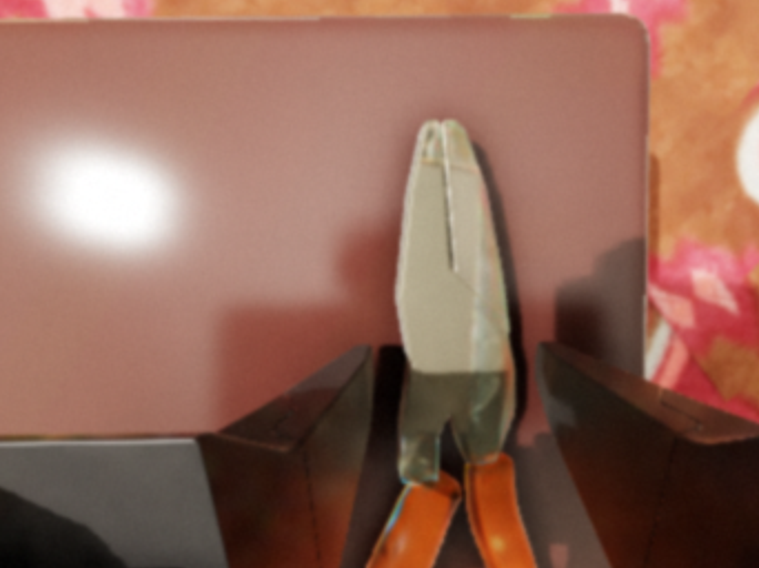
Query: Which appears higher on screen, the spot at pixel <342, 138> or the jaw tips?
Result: the spot at pixel <342, 138>
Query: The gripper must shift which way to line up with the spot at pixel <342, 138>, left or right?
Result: left
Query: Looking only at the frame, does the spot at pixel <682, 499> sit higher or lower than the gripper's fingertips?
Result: lower
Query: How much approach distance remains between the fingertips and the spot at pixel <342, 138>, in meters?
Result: 0.022
